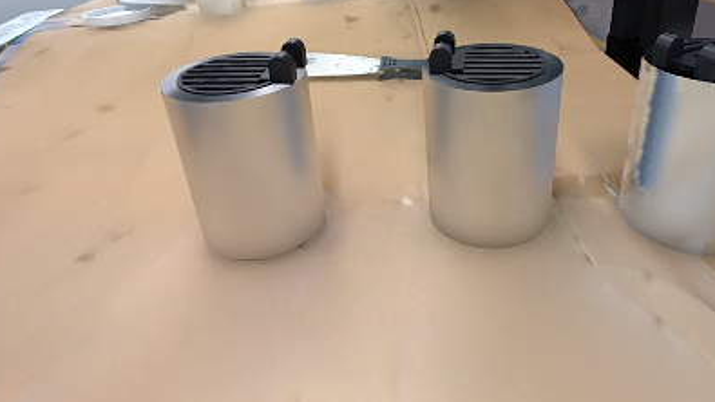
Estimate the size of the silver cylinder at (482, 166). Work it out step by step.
Actual span ≈ 13.0 cm
Endpoints: (475, 247), (495, 43)
Span in the image = √((495 − 475)² + (247 − 43)²) = 205 px
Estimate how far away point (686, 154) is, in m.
0.27
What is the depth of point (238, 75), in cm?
28.4
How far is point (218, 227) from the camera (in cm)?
29.6
